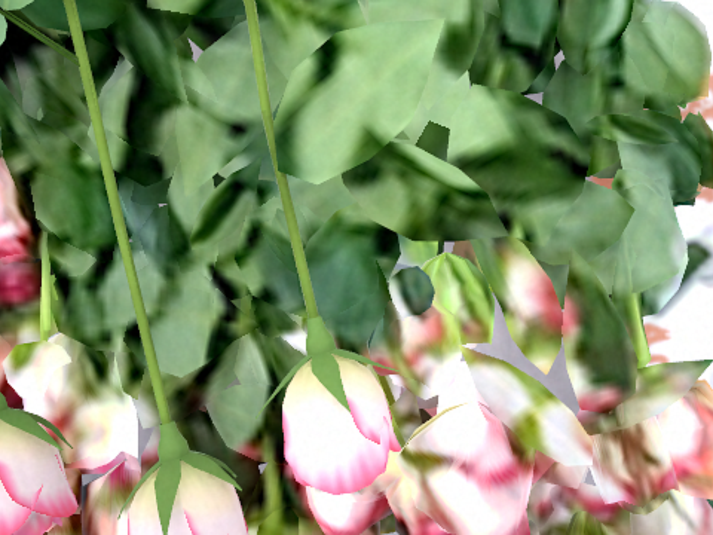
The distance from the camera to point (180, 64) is 10.9 inches.
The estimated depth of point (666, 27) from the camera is 14.5 inches.
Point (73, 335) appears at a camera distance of 12.9 inches.
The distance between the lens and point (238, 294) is 12.4 inches.
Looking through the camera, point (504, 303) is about 12.3 inches away.
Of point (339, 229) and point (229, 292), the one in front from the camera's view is point (339, 229).
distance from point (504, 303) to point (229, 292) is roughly 5.1 inches
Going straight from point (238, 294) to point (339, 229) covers 2.9 inches.
